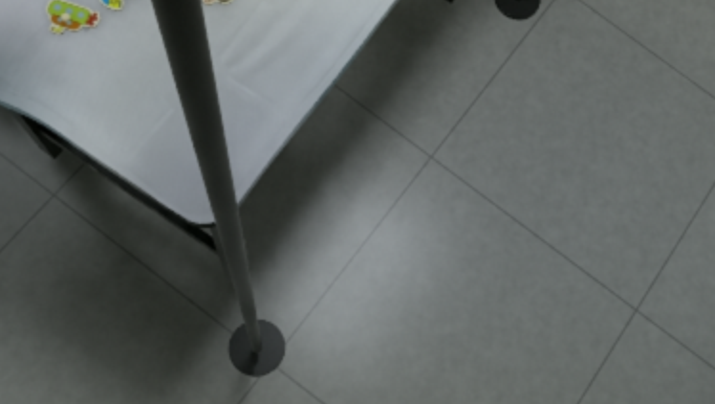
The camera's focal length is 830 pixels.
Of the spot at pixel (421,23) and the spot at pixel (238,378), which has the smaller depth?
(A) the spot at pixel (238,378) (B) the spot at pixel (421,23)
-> A
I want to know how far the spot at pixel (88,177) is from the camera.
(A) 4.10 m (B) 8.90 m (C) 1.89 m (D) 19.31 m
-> C
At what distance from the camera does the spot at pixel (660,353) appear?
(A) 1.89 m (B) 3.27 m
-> A
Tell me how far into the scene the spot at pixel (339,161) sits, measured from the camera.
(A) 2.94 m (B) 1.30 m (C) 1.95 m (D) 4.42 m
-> C
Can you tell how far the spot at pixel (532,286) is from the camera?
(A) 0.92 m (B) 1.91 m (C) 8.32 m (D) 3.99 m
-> B
